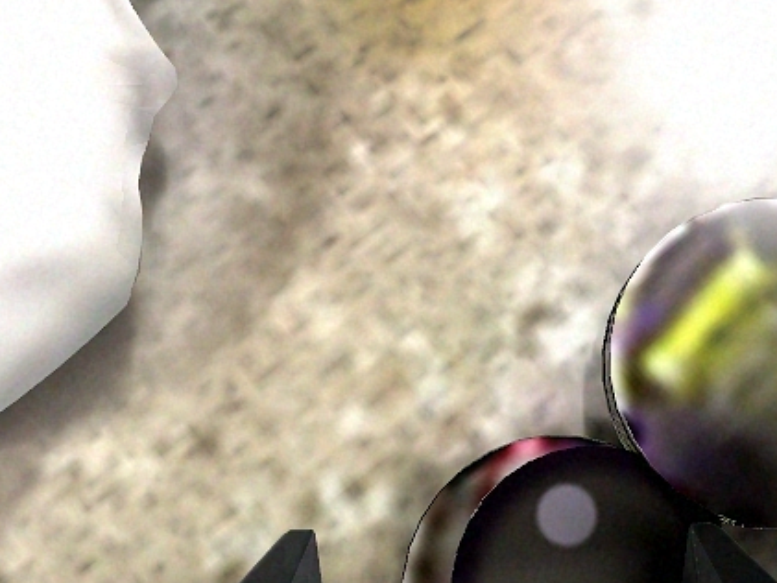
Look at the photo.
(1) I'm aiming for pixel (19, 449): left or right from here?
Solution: left
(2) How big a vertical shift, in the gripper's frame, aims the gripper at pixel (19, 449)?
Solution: up by 0.004 metres
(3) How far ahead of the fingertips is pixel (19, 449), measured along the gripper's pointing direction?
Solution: 0.018 metres
